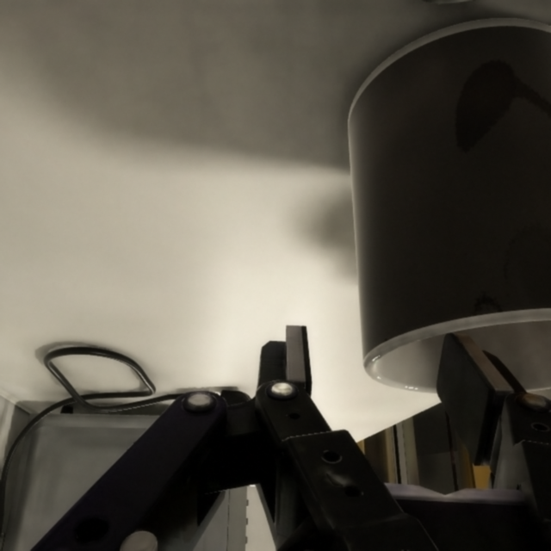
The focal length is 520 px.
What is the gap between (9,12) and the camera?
6.51 inches

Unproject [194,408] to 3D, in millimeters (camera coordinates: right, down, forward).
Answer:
(-17, 29, 113)

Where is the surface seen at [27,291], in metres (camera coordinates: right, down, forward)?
(-0.175, 0.011, 0.370)

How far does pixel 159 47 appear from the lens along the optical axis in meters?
0.177

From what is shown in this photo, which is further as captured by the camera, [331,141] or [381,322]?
[331,141]

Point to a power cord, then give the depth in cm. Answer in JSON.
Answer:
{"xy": [7, 463], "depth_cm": 65.4}

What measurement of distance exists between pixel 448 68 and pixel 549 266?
0.071 metres

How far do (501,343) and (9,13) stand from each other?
0.207 meters

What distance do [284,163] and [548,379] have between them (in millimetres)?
137

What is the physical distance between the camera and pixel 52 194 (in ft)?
0.847

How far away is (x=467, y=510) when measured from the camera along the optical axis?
0.296ft

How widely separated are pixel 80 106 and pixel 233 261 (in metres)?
0.143

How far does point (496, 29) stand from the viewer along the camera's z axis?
162mm

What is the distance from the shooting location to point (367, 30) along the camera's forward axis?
0.171 metres

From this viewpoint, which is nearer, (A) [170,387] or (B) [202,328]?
(B) [202,328]

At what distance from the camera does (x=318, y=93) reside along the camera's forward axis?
19.6 centimetres

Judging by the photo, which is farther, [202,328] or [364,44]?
[202,328]

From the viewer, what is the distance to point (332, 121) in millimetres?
210
